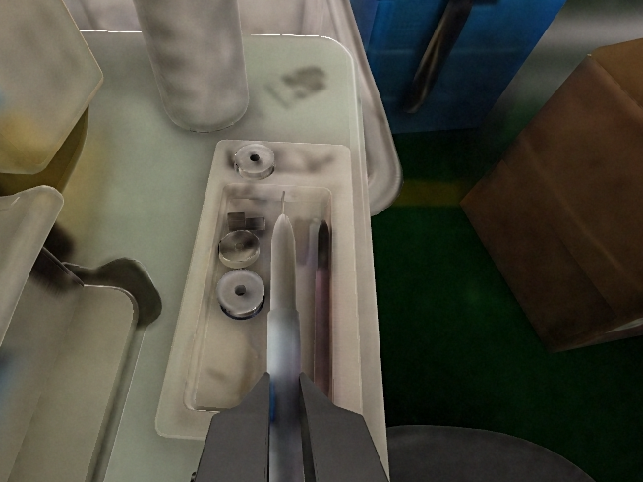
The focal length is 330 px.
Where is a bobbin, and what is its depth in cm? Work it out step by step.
Pixel: (262, 159)
Edge pixels: (234, 162), (274, 162)
Size in pixels = 274 − 234 = 40 px
Physical size ≈ 2.5 cm
Depth = focal length × physical size / size in pixels = 330 × 2.5 / 40 = 20.6 cm
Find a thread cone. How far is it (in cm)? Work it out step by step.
Pixel: (190, 73)
Edge pixels: (146, 49), (241, 38)
Size in pixels = √((241 − 146)² + (49 − 38)²) = 96 px
Physical size ≈ 5.6 cm
Depth = focal length × physical size / size in pixels = 330 × 5.6 / 96 = 19.2 cm
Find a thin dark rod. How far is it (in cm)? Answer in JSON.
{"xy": [320, 340], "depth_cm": 16.5}
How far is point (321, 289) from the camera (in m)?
0.178
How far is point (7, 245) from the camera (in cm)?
9.5
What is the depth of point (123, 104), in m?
0.248
